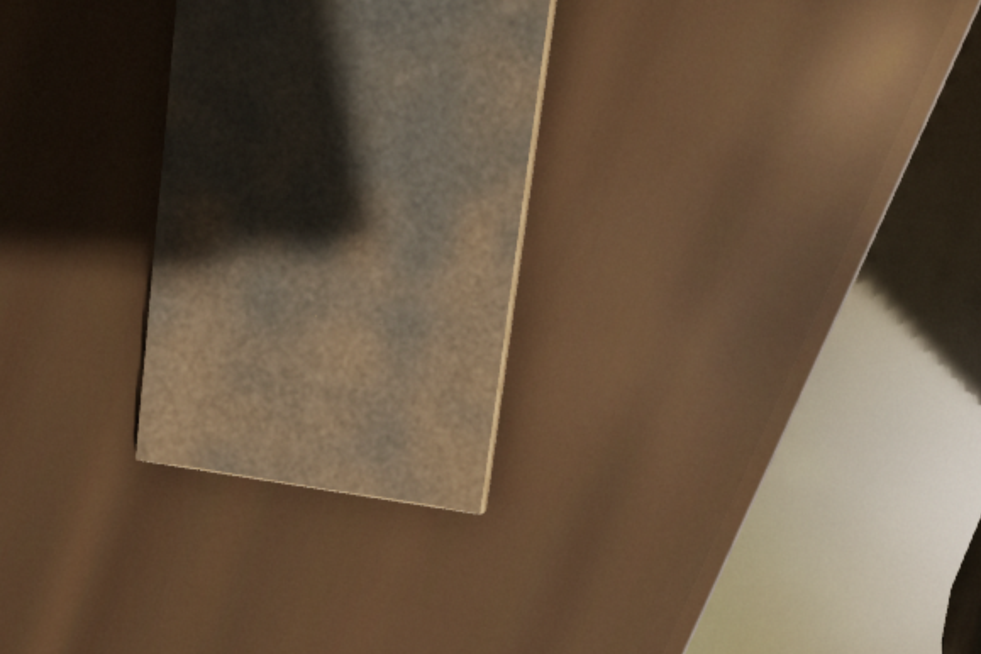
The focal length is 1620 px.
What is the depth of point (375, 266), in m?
0.276
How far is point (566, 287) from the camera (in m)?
0.276
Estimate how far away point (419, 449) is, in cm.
28.1
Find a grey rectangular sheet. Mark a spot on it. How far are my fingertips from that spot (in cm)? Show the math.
Where the fingertips would meet: at (315, 568), depth ~ 10.1 cm
Grey rectangular sheet: at (410, 141), depth ~ 27.1 cm
Forward = object depth - fingertip depth = 27.1 - 10.1 = 17.0 cm
Right of the fingertips ~ 1.0 cm
Down from the fingertips ~ -5.2 cm
Straight-line distance = sqrt(forward**2 + right**2 + down**2) = sqrt(17.0**2 + 1.0**2 + (-5.2)**2) = 17.8 cm
